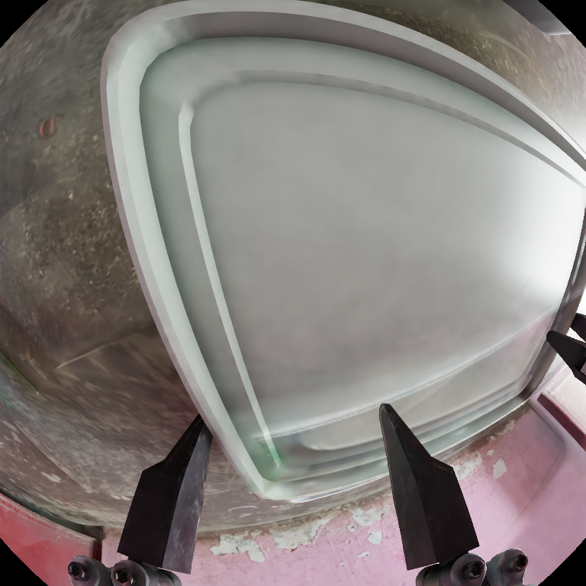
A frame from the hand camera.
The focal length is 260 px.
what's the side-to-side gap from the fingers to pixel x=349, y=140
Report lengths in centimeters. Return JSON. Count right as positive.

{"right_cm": 1.2}

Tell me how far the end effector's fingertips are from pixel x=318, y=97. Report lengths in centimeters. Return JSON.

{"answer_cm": 9.5}

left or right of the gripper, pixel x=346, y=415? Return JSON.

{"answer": "right"}

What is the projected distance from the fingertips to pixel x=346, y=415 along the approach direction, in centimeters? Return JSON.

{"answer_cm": 0.8}

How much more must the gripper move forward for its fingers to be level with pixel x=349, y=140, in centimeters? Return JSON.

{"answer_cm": 0.7}

